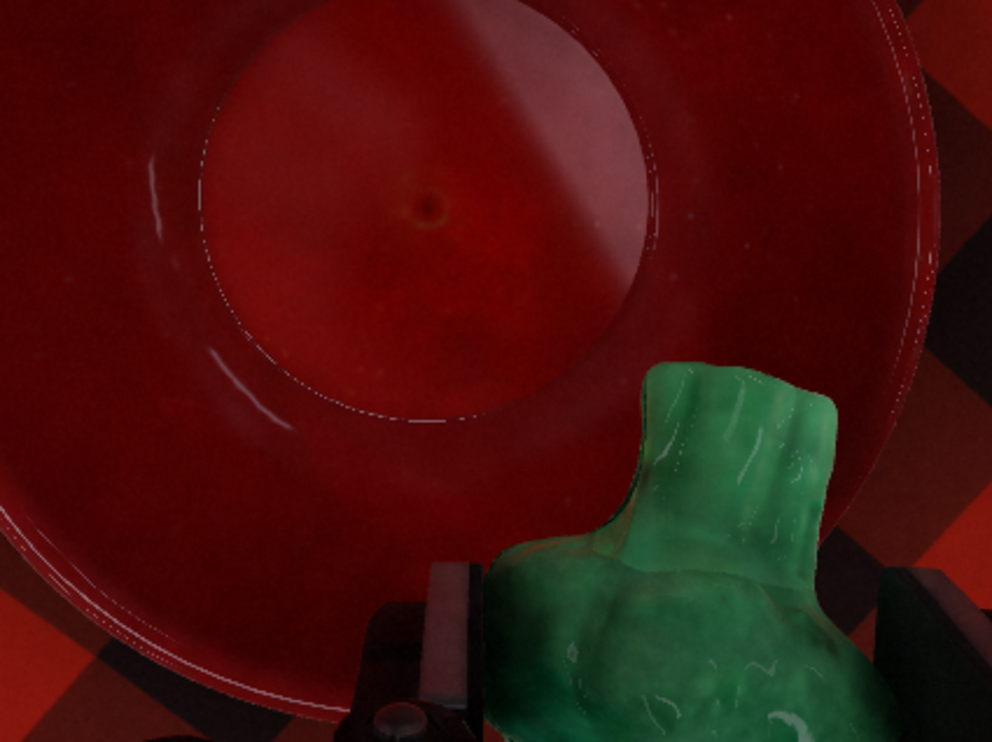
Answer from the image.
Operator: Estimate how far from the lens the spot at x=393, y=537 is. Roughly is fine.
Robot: approximately 25 centimetres
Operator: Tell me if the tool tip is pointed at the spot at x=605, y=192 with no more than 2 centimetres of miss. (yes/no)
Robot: no
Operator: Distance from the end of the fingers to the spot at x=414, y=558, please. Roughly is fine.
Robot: approximately 9 centimetres
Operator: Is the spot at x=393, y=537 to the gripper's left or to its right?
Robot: left
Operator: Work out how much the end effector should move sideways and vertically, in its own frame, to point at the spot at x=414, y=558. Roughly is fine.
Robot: 4 centimetres left / 2 centimetres down
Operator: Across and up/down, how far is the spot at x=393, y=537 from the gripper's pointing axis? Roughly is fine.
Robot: 4 centimetres left / 2 centimetres down
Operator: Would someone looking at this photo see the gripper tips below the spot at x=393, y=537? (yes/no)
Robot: yes
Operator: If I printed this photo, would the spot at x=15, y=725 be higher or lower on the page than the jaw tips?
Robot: lower
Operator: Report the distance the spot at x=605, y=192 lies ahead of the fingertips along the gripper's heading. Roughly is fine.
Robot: approximately 10 centimetres
